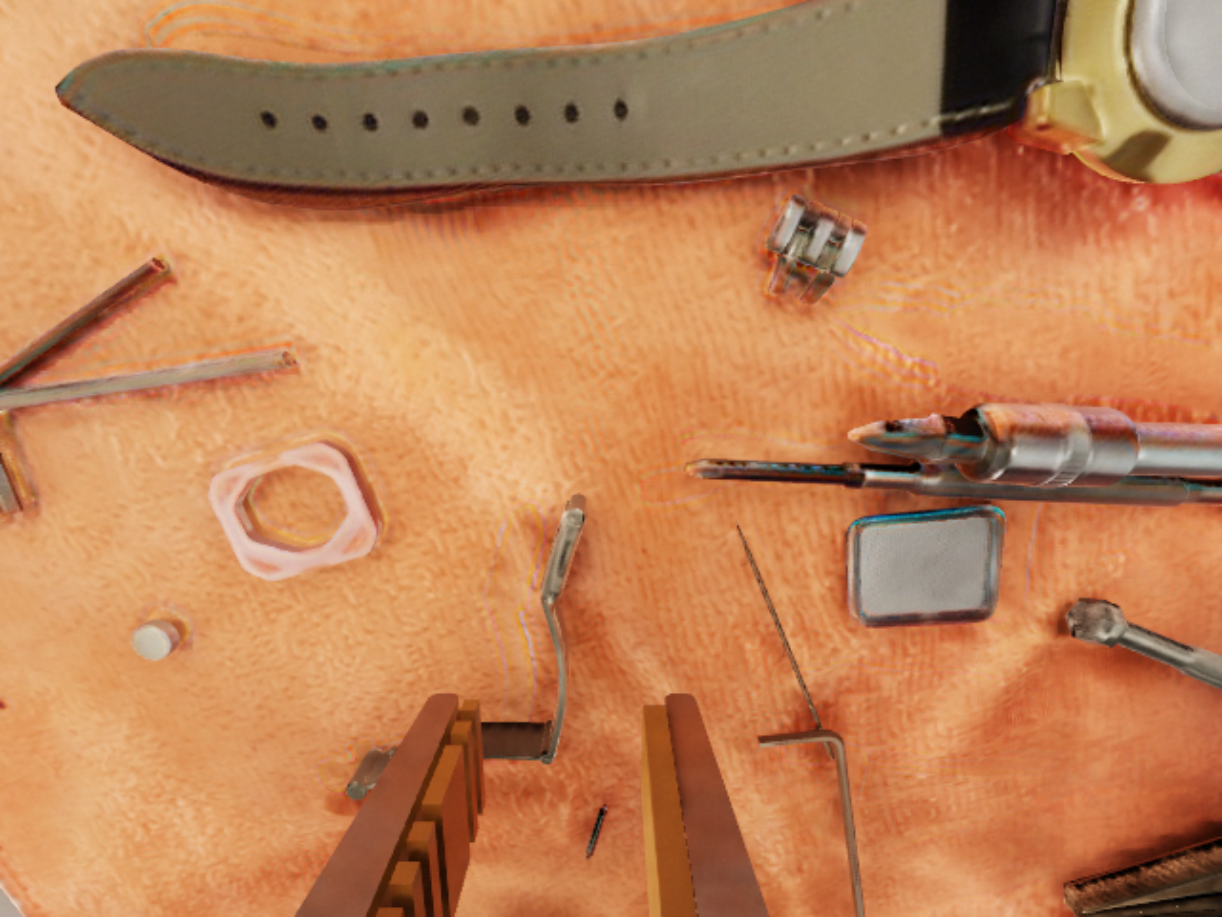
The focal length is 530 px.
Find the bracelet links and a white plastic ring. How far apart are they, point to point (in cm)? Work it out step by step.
Bracelet links: pixel (810, 245), depth ≈ 7.3 cm
White plastic ring: pixel (327, 453), depth ≈ 8.0 cm
Offset in the image plane ≈ 7.6 cm
Depth offset = 8.0 − 7.3 = 0.7 cm
Total distance = √(offset in the image plane² + depth offset²) = √(7.6² + 0.7²) = 7.6 cm
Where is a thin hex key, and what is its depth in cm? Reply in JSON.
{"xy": [842, 786], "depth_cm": 9.3}
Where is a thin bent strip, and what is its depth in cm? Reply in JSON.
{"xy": [575, 516], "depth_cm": 7.6}
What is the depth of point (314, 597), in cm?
9.0
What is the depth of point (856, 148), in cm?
6.3
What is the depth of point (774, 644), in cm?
9.1
